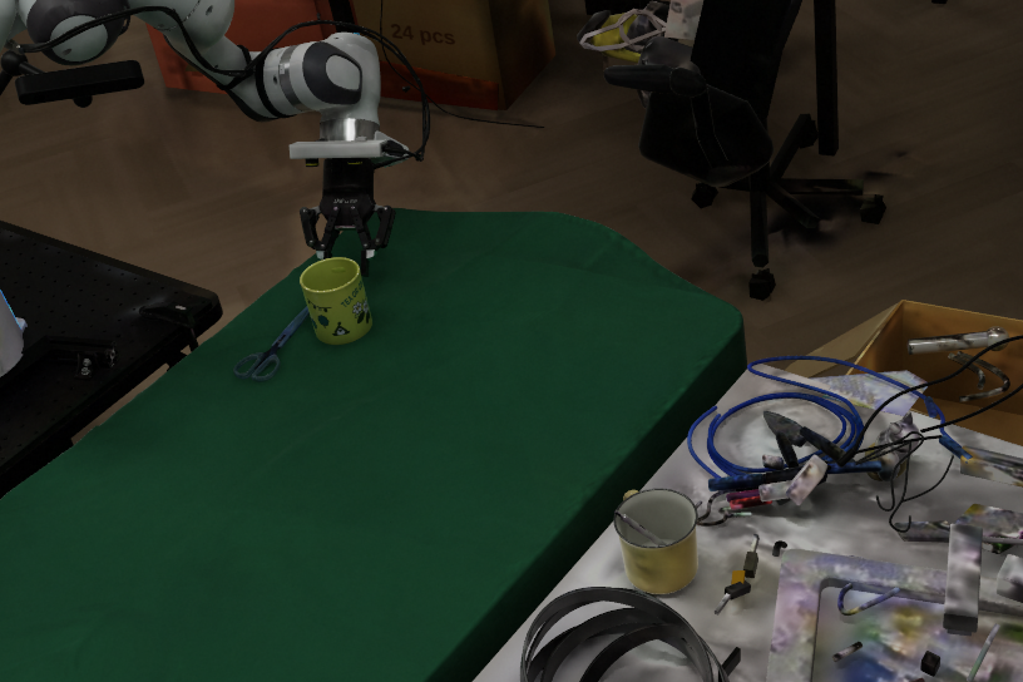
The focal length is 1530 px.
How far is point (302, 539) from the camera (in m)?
1.87
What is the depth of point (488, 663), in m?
1.72
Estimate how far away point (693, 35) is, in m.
3.13
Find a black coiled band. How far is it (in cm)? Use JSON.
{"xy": [687, 634], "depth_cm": 163.5}
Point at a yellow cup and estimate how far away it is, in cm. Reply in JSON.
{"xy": [334, 306], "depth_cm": 213.7}
